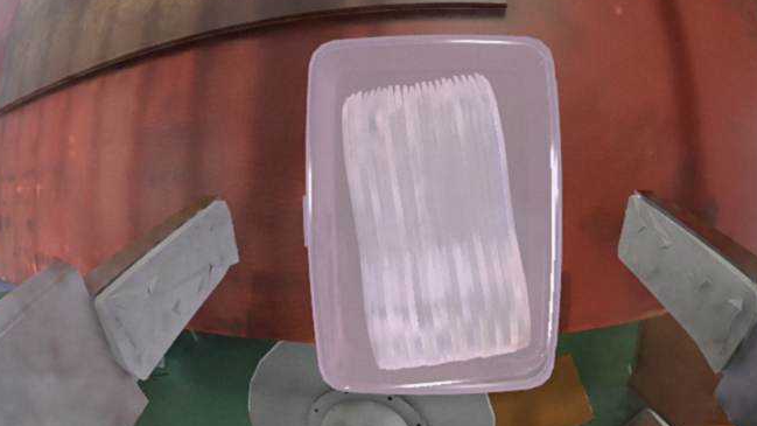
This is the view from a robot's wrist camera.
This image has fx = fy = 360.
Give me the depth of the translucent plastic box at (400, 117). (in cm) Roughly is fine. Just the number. 8
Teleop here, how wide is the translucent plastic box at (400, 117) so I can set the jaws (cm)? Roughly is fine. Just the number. 6
